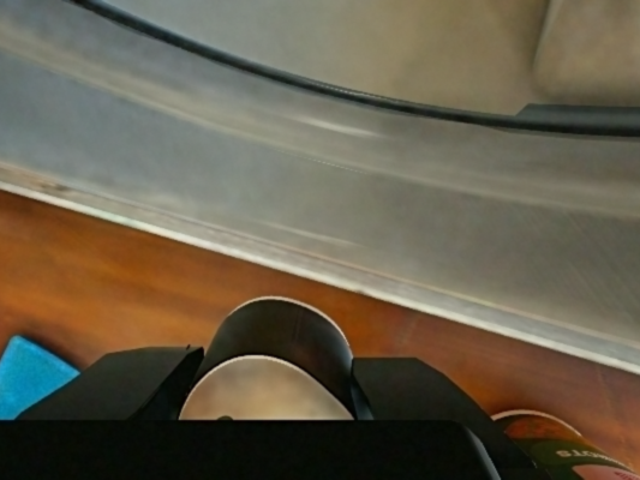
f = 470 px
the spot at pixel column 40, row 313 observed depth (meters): 0.224
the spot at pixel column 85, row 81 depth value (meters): 0.122
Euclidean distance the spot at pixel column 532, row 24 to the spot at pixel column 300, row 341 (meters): 0.092
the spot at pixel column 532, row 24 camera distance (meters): 0.112
